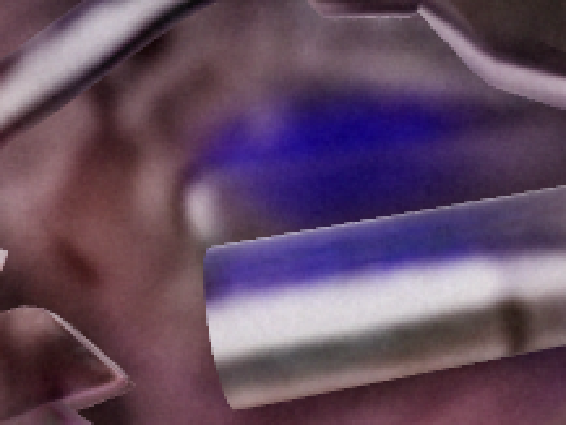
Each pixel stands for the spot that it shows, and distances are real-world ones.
**Question:** Judging from the image, how far is the spot at pixel (241,374) from the spot at pixel (439,303)?
**Answer:** 1.2 inches

**Question:** What distance separates the spot at pixel (223,277) from the spot at pixel (536,277)?
**Answer:** 1.8 inches

**Question:** How far from the camera would you say the spot at pixel (520,316) is?
**Answer:** 8.3 inches

**Question:** From the camera's point of view, is the spot at pixel (439,303) more than 6 inches away?
**Answer:** yep

**Question:** Depth to the spot at pixel (223,277), please.
**Answer:** 8.5 inches

**Question:** Find the distance between the spot at pixel (48,329) and the camera.
**Answer:** 8.8 inches

**Question:** please estimate depth for the spot at pixel (345,329)
**Answer:** 8.3 inches

